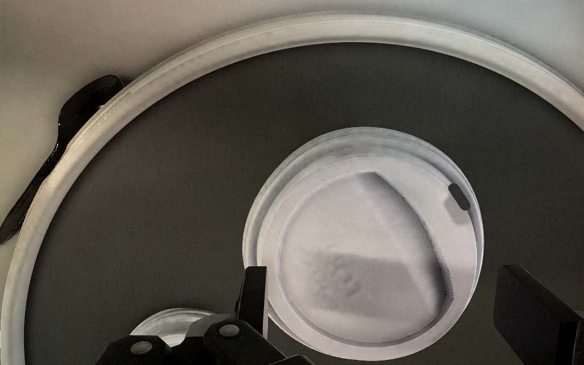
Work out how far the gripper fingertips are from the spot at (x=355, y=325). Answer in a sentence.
I estimate 2.5 cm.

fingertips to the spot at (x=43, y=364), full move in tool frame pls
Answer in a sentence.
In the gripper's own frame, the offset from the fingertips to the spot at (x=43, y=364) is 19.2 cm left, 12.4 cm down and 14.4 cm forward.

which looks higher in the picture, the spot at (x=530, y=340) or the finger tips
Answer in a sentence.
In the picture, the finger tips appear higher than the spot at (x=530, y=340).

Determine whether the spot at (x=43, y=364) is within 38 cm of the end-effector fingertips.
yep

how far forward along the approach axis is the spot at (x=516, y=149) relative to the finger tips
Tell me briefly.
The spot at (x=516, y=149): 14.2 cm.

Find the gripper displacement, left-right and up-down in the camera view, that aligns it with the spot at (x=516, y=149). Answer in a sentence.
Move 10.8 cm right and 2.0 cm up to align with the spot at (x=516, y=149).

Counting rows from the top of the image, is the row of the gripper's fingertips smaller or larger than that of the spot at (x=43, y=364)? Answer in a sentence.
The row number is smaller for the gripper's fingertips.

